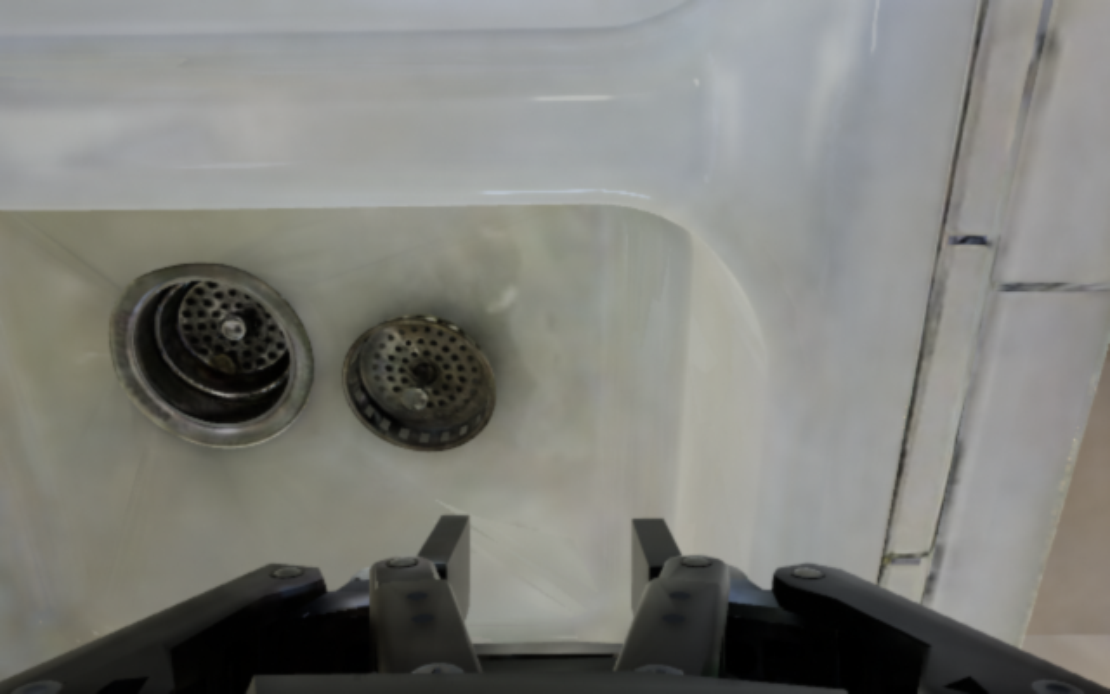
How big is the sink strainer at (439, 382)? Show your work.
Actual span ≈ 8.3 cm
Edge pixels: (342, 382), (495, 382)
Span in the image = 495 - 342 = 153 px
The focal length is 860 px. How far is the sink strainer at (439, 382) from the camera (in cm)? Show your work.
Distance = focal length × actual span / span in the image = 860 × 8.3 / 153 = 46.7 cm
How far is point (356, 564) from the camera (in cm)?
53.8
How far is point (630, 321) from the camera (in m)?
0.463
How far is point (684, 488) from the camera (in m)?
0.449
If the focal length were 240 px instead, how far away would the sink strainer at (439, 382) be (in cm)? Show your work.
Distance = focal length × actual span / span in the image = 240 × 8.3 / 153 = 13.0 cm
